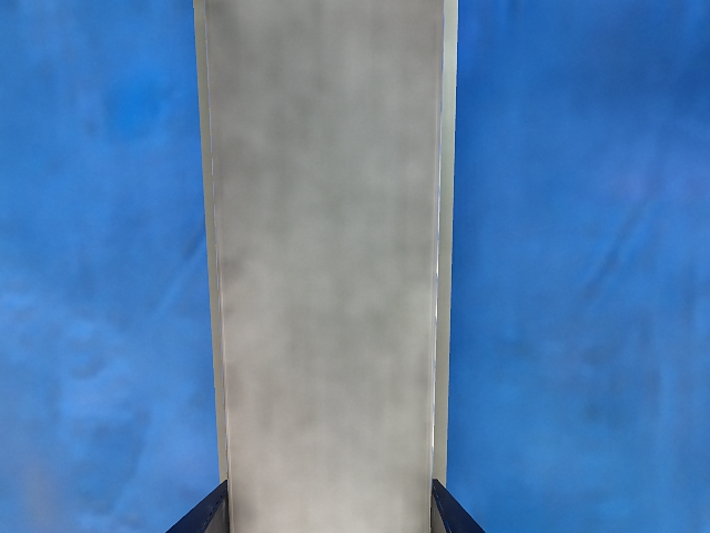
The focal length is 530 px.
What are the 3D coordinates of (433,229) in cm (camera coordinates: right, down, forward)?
(1.3, -0.6, 8.8)

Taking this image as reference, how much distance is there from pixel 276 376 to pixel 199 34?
6.6 cm

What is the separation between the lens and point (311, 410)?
94 millimetres

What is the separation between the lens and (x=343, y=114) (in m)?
0.085

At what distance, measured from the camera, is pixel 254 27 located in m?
0.082

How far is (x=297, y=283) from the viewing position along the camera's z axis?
90 mm

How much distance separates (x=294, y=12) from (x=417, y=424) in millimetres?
72

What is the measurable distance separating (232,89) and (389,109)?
0.025 meters

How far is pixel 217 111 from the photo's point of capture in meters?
0.085

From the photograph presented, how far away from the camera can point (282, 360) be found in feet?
0.302

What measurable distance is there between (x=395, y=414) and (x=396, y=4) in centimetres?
6.8

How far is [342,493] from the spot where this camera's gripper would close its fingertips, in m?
0.011

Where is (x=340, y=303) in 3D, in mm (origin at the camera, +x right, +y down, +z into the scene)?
(-3, 6, 90)

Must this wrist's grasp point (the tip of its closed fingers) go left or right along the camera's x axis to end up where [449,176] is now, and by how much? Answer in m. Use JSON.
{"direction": "right", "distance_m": 0.024}

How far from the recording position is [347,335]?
0.299 ft

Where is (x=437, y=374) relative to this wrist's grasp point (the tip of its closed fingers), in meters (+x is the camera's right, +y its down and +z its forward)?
(0.023, -0.022, 0.007)

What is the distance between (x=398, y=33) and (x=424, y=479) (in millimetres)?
77

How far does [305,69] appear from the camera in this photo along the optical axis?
8.3 cm

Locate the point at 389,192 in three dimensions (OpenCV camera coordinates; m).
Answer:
(0.006, -0.012, 0.087)

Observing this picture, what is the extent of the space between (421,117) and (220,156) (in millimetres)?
33

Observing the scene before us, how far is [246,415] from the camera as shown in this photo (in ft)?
0.308
